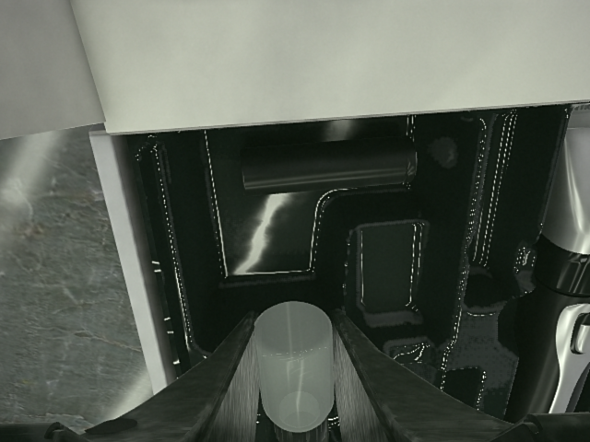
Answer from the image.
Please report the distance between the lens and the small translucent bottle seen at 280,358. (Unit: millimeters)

117 mm

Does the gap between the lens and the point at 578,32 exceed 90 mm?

Yes

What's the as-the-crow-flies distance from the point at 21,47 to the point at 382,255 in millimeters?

148 mm

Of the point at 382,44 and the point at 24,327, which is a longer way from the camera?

The point at 24,327

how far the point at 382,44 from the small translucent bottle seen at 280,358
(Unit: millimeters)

82 mm

